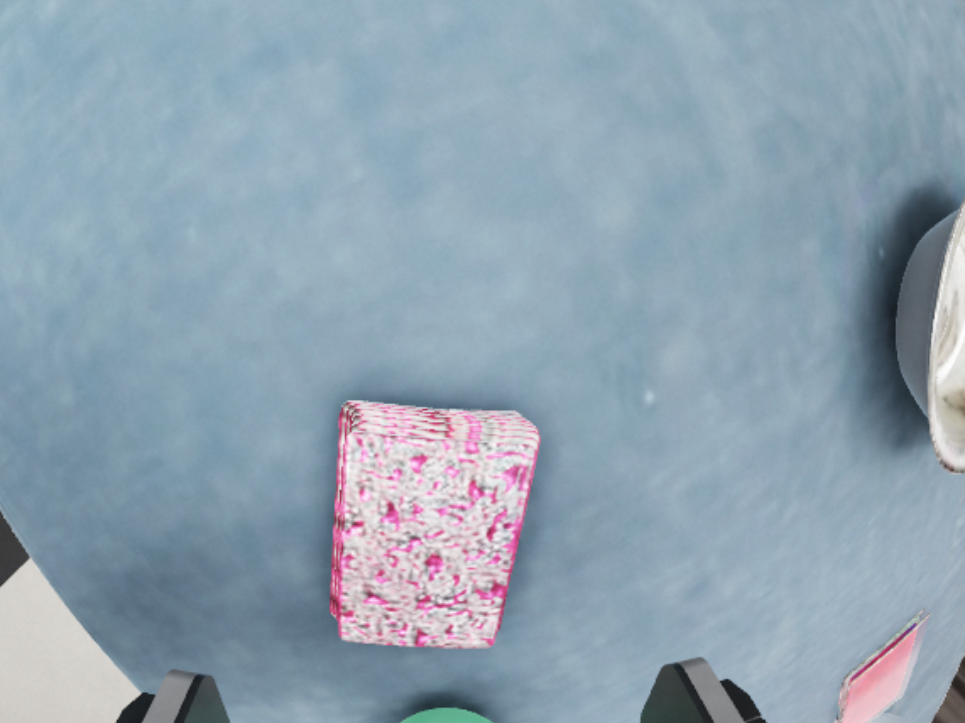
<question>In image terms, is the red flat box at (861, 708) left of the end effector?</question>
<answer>no</answer>
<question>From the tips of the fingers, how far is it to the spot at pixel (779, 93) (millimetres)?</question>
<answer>about 218 millimeters</answer>
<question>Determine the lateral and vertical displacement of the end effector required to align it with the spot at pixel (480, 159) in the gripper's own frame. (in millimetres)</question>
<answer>16 millimeters right / 102 millimeters up</answer>
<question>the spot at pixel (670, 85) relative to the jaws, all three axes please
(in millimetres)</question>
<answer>83 millimeters right / 134 millimeters up / 99 millimeters forward</answer>
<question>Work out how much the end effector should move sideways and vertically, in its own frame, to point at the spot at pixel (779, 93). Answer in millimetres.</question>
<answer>134 millimeters right / 141 millimeters up</answer>
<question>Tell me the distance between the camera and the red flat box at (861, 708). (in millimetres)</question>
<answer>about 215 millimeters</answer>
